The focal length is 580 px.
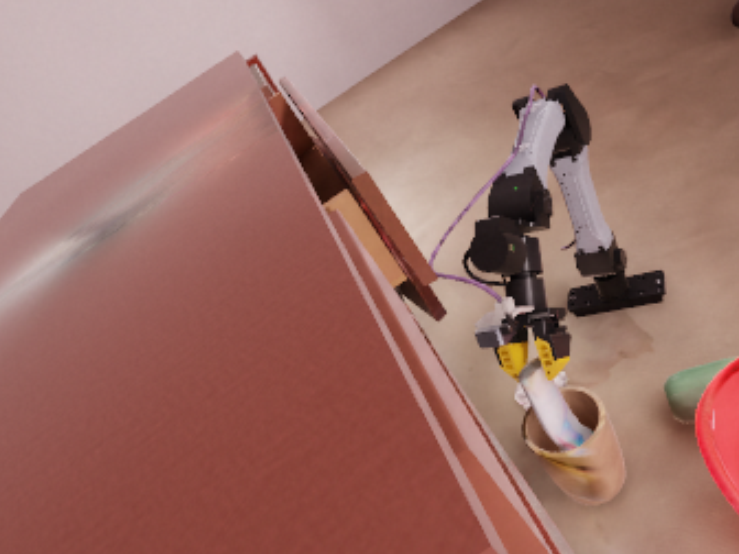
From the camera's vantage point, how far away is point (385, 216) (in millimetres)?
473

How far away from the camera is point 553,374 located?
751 mm

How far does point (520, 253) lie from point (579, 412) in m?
0.308

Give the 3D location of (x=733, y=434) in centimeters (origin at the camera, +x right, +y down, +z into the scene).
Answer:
(42.4, 17.9, 59.7)

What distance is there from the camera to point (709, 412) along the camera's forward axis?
1.852ft

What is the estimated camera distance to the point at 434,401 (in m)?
0.225

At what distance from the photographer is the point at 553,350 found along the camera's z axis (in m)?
0.735

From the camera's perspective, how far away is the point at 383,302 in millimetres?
303

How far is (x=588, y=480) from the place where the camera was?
0.790 metres

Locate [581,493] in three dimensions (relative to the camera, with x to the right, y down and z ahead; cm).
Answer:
(33.1, 33.0, 81.9)

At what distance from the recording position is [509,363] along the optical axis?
78.9cm

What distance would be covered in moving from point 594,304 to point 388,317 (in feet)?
3.177

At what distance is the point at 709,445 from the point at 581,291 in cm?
67.9

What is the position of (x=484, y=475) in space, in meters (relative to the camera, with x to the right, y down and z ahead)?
(0.045, 0.074, 0.205)

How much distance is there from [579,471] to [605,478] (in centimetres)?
5.7

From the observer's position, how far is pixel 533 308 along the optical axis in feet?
2.471
